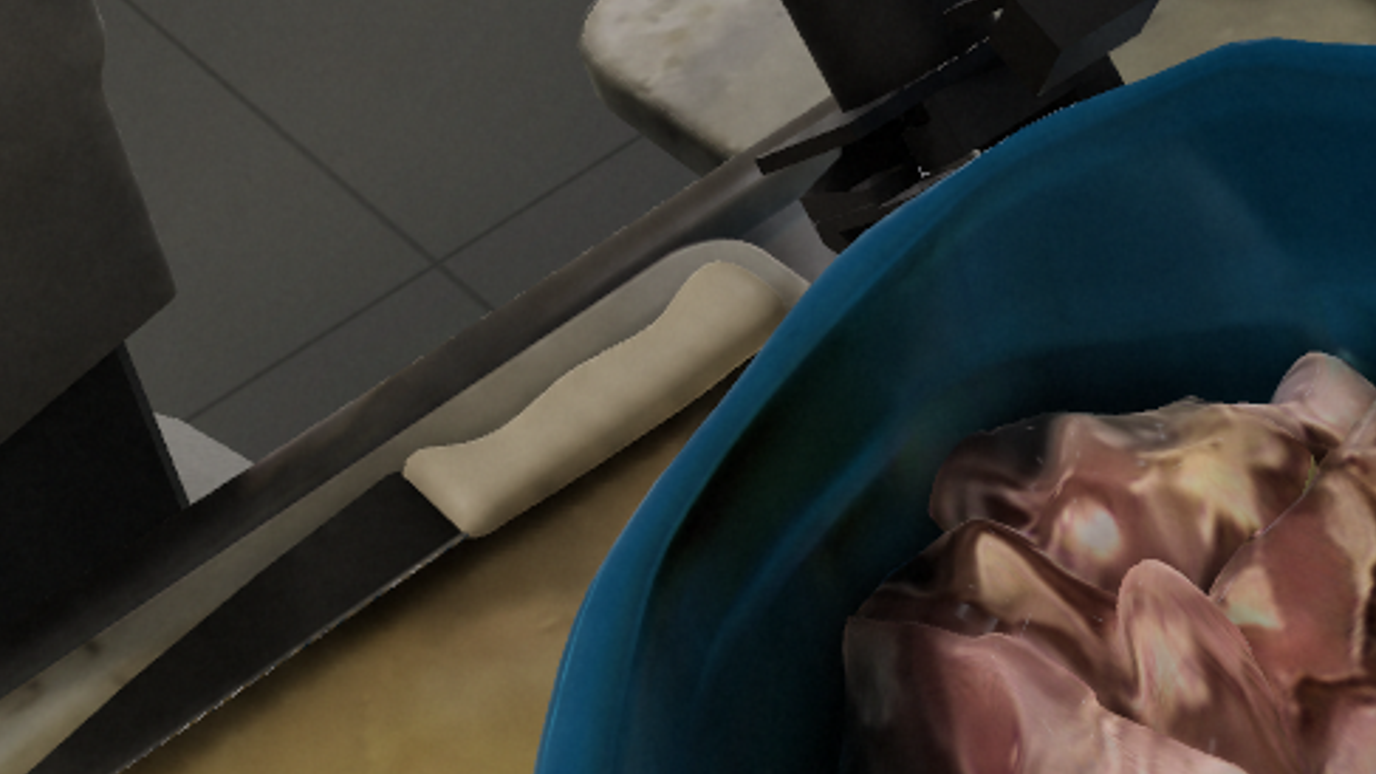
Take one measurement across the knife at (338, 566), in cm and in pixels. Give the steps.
Actual size: about 26.7 cm
Edges: (40, 760), (771, 287)
Apparent size = sqrt((771 - 40)^2 + (760 - 287)^2) = 871 px
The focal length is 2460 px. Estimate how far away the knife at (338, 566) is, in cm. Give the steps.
Depth = focal length * actual size / apparent size = 2460 * 26.7 / 871 = 75.4 cm
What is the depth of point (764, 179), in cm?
88.5
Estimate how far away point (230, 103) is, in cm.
236.3
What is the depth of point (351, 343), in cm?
210.3
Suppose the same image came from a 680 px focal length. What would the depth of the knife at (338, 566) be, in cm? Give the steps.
Depth = focal length * actual size / apparent size = 680 * 26.7 / 871 = 20.8 cm
